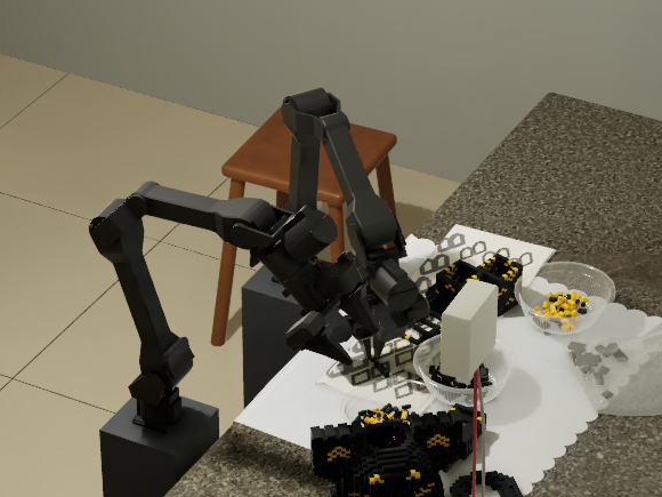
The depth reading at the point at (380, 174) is 5.74 metres.
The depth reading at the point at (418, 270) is 4.72 metres.
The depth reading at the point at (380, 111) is 6.40 metres.
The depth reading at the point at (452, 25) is 6.17 metres.
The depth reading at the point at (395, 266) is 4.32 metres.
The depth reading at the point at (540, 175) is 4.99 metres.
